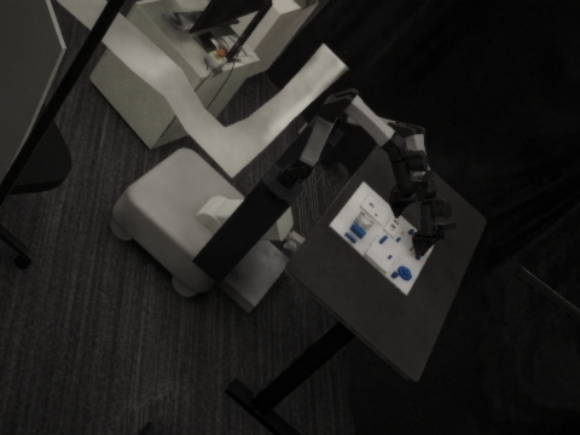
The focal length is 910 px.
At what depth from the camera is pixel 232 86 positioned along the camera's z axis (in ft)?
13.925

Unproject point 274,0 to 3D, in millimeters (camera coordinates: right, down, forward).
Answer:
(-76, -1090, 4557)

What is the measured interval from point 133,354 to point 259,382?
0.557 m

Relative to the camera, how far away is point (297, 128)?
4.994 metres

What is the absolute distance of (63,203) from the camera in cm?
368.0

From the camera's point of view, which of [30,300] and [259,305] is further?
[259,305]

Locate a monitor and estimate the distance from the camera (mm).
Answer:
(214, 11), 3705 mm

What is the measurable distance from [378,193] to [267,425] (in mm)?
1016

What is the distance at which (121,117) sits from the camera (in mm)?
4199

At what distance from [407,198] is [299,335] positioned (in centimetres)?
112.3

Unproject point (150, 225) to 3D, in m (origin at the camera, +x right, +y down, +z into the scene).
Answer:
(-0.554, 0.031, 3.610)

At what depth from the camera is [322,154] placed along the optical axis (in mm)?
3698

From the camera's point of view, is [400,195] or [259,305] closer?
[400,195]

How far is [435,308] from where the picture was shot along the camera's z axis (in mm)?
3373

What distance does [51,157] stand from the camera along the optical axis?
3112mm

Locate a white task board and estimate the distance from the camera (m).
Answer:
[381,218], 3.510 m

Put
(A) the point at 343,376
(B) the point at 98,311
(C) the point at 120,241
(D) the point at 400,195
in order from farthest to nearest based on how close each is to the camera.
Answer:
(A) the point at 343,376 → (C) the point at 120,241 → (B) the point at 98,311 → (D) the point at 400,195

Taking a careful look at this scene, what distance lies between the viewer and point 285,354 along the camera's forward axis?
3867 mm

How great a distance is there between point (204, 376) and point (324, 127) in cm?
112.1
